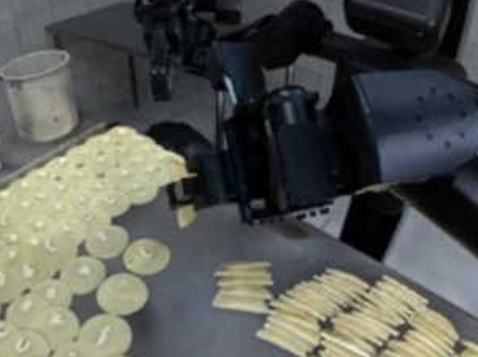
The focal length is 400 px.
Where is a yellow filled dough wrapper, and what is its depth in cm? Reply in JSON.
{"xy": [131, 289], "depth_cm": 68.5}
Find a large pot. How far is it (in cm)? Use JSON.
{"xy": [54, 99], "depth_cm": 98.9}
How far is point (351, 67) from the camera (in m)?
0.605
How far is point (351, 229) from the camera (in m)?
1.061
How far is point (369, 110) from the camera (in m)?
0.233
